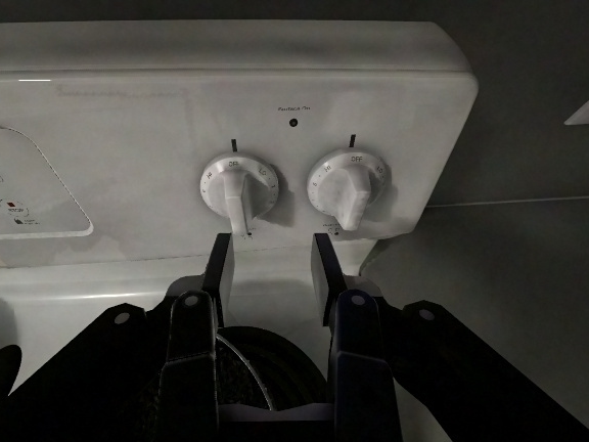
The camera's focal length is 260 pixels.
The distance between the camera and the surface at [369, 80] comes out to 14.3 cm.
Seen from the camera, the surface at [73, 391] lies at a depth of 5.6 cm.
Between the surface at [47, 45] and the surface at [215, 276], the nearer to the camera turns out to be the surface at [215, 276].
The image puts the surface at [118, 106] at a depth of 13.5 cm.
